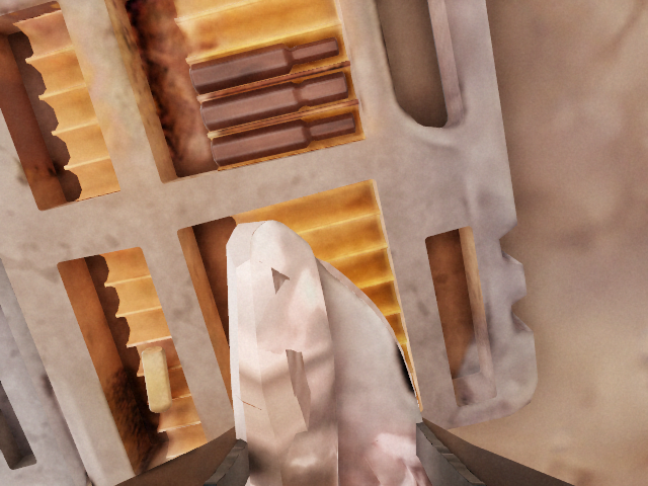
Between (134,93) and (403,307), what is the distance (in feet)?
0.417

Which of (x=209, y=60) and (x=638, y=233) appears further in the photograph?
(x=638, y=233)

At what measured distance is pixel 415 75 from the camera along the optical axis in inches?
8.31

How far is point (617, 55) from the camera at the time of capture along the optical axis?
211mm

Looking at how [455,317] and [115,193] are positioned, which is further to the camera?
[455,317]

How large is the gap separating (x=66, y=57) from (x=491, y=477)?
0.194m

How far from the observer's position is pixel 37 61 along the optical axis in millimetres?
189

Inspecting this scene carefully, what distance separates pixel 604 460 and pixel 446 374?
0.366 feet

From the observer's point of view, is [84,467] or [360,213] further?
[84,467]

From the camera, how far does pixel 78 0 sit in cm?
17.6

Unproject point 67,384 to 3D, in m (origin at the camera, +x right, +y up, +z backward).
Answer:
(-0.103, -0.057, -0.208)

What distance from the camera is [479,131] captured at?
18.8 cm

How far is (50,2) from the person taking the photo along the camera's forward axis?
0.177 meters

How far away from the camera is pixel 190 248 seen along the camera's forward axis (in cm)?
20.8

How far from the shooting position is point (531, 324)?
0.776 ft

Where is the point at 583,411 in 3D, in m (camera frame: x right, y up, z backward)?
(0.124, -0.080, -0.247)

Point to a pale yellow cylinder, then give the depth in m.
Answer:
[151,359], 0.205 m

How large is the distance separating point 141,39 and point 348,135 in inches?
3.46
